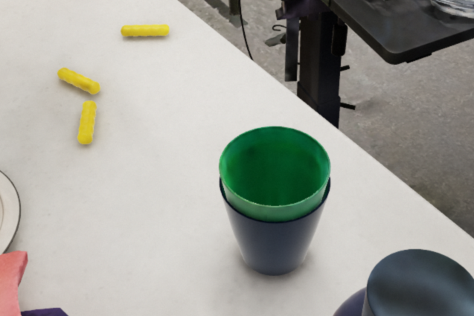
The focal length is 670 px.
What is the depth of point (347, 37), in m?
2.226
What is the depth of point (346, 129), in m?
1.892
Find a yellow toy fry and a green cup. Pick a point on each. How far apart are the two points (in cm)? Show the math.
Yellow toy fry: pixel (84, 133), depth ≈ 61.8 cm
Green cup: pixel (263, 174), depth ≈ 52.0 cm
Gap in the image plane ≈ 16.8 cm
Depth gap = 61.8 - 52.0 = 9.8 cm
Total distance = √(gap in the image plane² + depth gap²) = √(16.8² + 9.8²) = 19.4 cm
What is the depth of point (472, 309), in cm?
24.2
